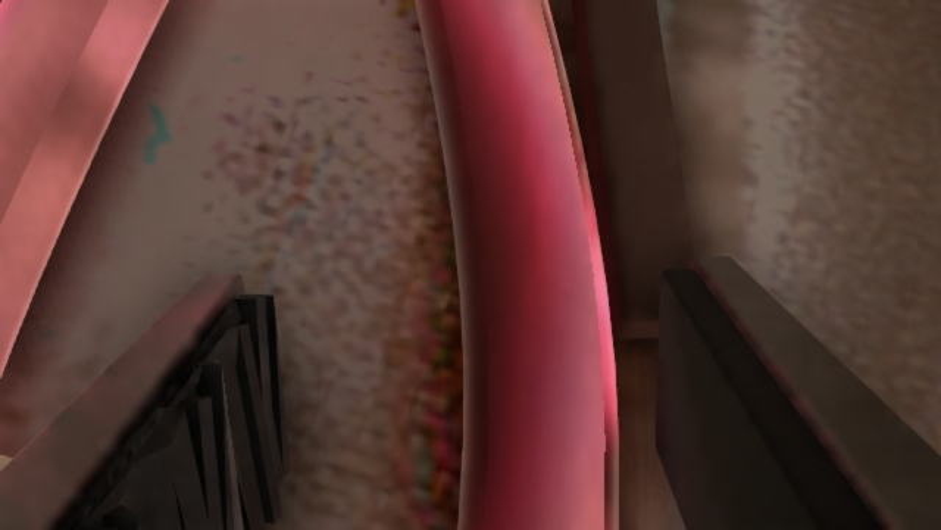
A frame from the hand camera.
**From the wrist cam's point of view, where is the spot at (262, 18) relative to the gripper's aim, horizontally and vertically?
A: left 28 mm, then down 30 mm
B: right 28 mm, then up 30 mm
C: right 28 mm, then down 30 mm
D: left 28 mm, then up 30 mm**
D

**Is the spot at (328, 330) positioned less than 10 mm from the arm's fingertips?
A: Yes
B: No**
B

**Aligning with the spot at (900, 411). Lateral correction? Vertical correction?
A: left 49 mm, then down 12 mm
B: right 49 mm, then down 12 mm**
B

